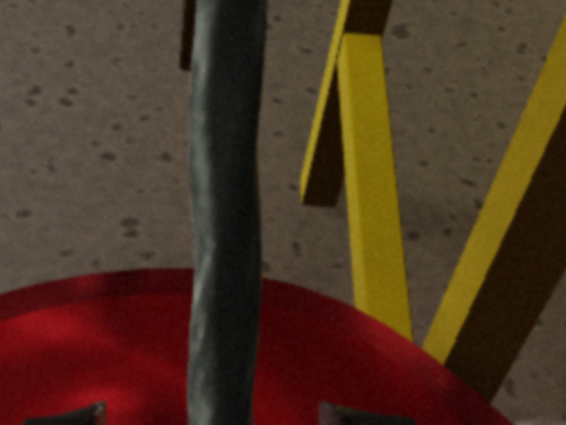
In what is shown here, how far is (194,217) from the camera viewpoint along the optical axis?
0.228m

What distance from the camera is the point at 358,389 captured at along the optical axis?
43.9 centimetres

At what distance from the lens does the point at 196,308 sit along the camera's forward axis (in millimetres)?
228

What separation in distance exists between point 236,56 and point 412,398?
0.768ft

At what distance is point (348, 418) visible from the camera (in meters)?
0.201

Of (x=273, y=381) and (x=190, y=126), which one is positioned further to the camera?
(x=273, y=381)

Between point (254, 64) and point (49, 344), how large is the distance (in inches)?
9.21

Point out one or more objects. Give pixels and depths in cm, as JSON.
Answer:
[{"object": "rod", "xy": [223, 68], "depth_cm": 21.8}]

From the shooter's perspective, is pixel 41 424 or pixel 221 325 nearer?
pixel 41 424

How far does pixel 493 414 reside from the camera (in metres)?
0.414

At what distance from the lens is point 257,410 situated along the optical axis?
470mm

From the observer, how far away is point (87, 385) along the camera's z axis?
0.452 metres

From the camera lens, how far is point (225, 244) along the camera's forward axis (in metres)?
0.223

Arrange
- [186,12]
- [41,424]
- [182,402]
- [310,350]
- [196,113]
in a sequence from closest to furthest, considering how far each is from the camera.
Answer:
[41,424] < [196,113] < [186,12] < [310,350] < [182,402]

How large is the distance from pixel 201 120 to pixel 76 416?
0.194ft

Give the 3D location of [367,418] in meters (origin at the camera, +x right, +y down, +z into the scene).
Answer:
(0.014, 0.034, 0.200)

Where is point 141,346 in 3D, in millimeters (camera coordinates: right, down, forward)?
(-52, 50, 442)

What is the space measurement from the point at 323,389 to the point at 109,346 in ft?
0.269
